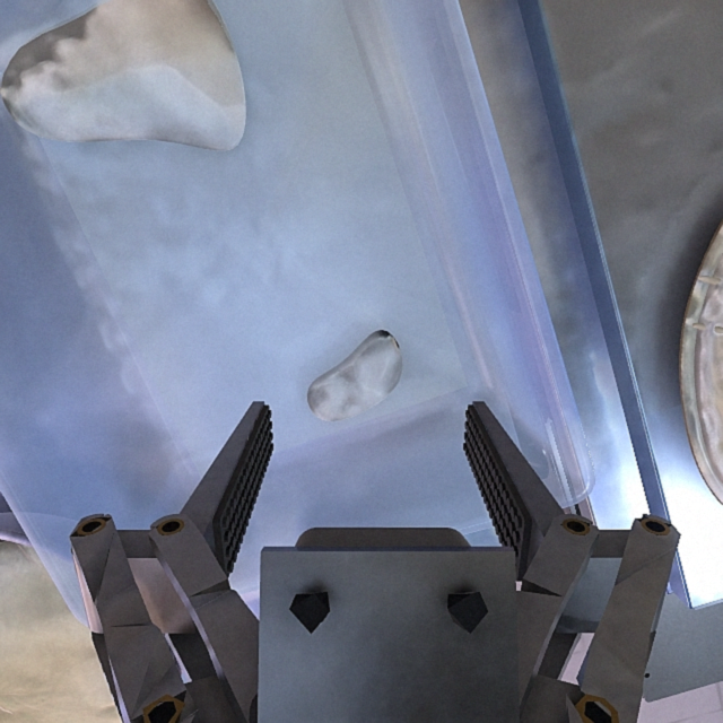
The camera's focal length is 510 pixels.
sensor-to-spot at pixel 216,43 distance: 32.3 centimeters
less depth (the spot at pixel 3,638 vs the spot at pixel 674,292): the spot at pixel 674,292
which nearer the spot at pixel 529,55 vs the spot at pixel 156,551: the spot at pixel 156,551
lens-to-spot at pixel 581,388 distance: 33.1 centimeters
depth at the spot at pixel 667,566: 10.6 centimeters
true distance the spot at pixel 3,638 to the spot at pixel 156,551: 35.5 centimeters
